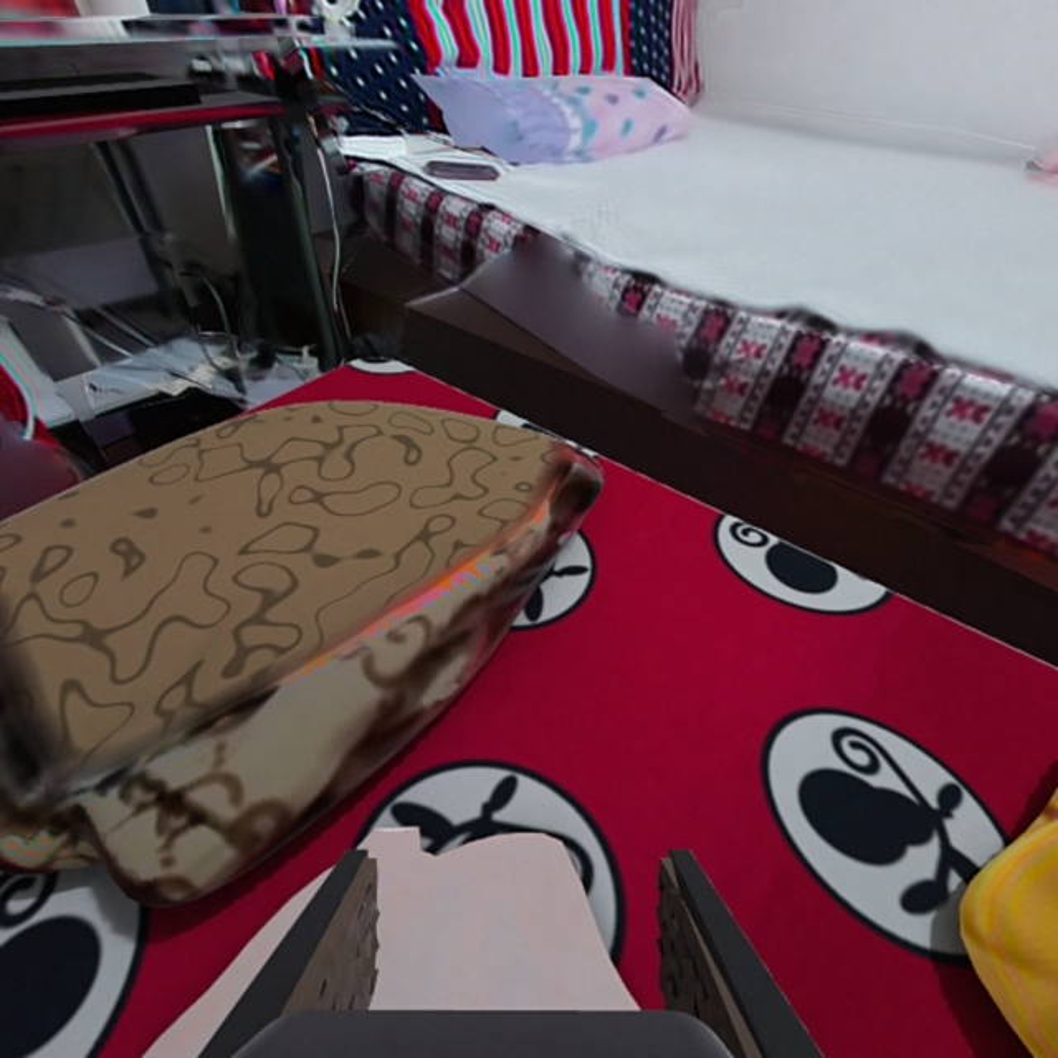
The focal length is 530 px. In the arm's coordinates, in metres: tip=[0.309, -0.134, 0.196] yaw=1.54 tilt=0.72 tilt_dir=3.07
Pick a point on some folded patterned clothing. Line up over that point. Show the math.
Folded patterned clothing: at (176, 700)
Spot straight below the gripper: (511, 982)
Error right in the image ≈ -0.160 m
Error up in the image ≈ 0.099 m
Image right, in the arm's axes = (cos(yaw), sin(yaw)) = (cos(1.54), sin(1.54)) = (0.031, 1.000)
Image up, in the arm's axes = (-sin(yaw), cos(yaw)) = (-1.000, 0.031)
Move = error right · image right + error up · image up = -0.160 · (0.031, 1.000) + 0.099 · (-1.000, 0.031) = (-0.104, -0.157) m
Goal = tip + move = (0.309, -0.134) + (-0.104, -0.157) = (0.205, -0.291) m
Distance to move = √((-0.104)² + (-0.157)²) = 0.188 m
Lined up already (within 0.02 m)? 0.188 ≥ 0.02, so no
